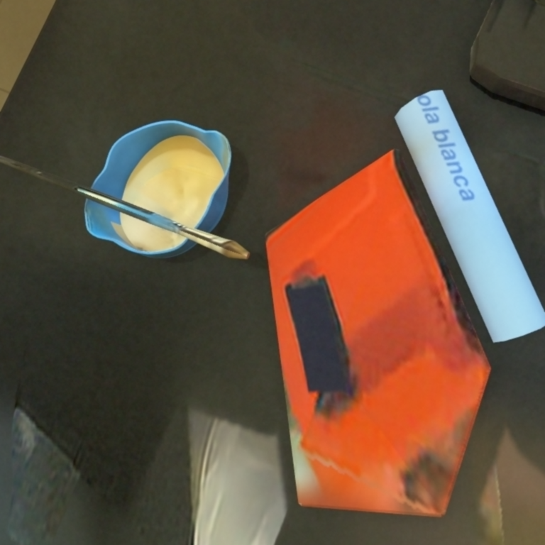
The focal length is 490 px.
Seen from the camera, the paint brush at (196,235) lies at a depth of 276 mm.
As the crow flies, the point at (384,382) to the paint brush at (196,235) is 138 mm.
The actual distance between the point at (385,487) and the point at (543,25) is close to 280 mm.
